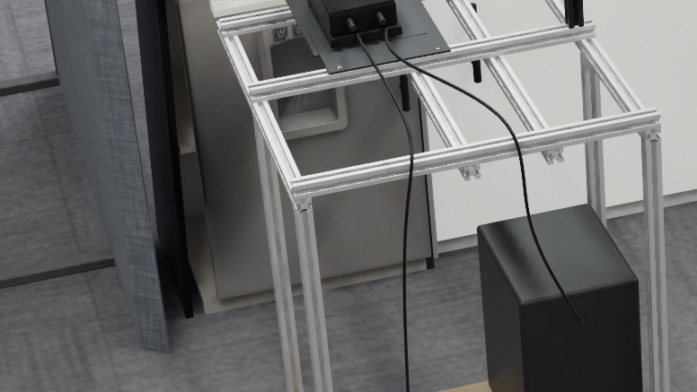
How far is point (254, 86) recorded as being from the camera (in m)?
3.355

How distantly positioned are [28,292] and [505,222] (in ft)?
3.097

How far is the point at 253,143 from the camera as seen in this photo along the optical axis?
12.668 ft

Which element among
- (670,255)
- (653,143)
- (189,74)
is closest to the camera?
(653,143)

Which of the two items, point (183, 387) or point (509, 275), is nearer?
point (509, 275)

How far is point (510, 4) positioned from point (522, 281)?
659 millimetres

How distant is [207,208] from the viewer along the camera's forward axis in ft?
12.784

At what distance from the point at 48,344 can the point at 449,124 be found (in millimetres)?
964

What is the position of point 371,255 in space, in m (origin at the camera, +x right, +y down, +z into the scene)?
(0.035, 0.091, 4.005)

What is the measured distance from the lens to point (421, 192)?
13.026 feet

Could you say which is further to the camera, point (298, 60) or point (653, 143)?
point (298, 60)

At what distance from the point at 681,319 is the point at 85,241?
98.2 centimetres

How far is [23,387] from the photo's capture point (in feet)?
12.721

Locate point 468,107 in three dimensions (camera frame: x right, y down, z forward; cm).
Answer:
(18.1, -13.4, 396.2)

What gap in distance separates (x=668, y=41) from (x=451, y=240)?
0.458 m

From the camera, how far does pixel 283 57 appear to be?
3.835 meters

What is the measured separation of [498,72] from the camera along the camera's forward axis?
11.037ft

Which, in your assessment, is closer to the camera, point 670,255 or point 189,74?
point 189,74

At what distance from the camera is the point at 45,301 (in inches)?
160.43

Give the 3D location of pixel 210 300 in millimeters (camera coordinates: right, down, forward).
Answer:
(-210, 160, 3994)

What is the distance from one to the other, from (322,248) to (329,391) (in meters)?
0.717

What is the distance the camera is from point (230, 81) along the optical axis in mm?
3801

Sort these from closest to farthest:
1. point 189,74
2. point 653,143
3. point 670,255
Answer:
point 653,143, point 189,74, point 670,255
